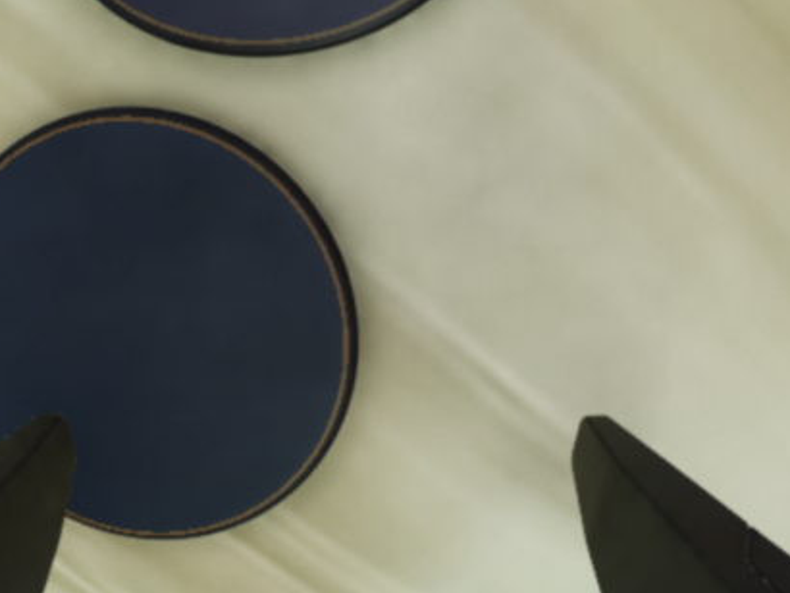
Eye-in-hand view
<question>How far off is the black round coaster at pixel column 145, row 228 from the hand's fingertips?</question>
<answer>Approx. 7 cm</answer>
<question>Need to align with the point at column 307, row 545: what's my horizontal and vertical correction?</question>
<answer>Left: 1 cm / down: 7 cm</answer>
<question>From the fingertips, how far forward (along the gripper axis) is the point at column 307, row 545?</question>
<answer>Approx. 4 cm</answer>
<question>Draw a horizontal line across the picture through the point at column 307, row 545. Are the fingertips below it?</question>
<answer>No</answer>
